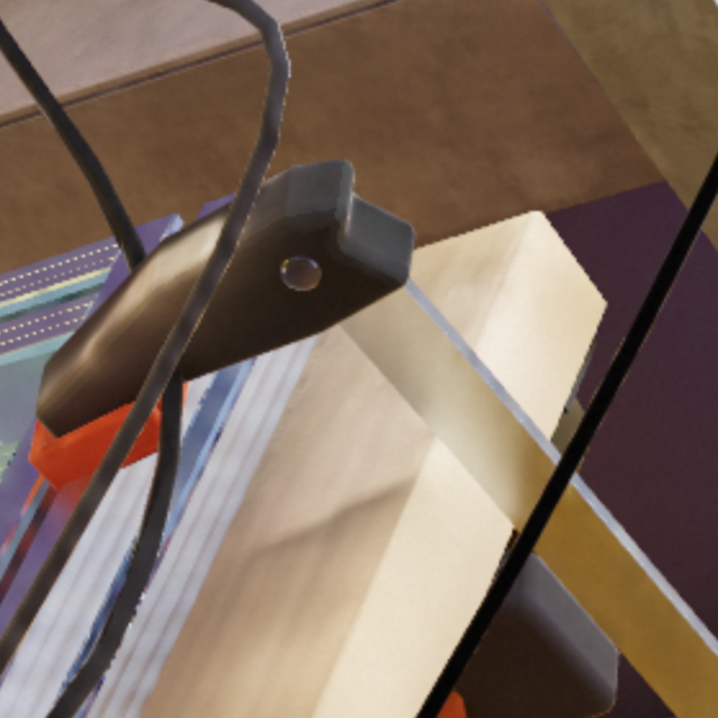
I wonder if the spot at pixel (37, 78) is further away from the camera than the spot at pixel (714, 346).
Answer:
No.
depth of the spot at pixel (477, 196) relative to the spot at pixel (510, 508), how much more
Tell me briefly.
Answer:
Estimated 11.7 in.
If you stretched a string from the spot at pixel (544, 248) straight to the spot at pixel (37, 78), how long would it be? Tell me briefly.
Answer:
Around 5.1 in, point to point.
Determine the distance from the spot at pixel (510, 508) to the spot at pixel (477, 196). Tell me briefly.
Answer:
About 12.1 in apart.
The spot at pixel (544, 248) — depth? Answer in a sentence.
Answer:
I'd estimate 46.4 in.
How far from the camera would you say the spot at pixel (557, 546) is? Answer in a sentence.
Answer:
I'd estimate 45.0 in.
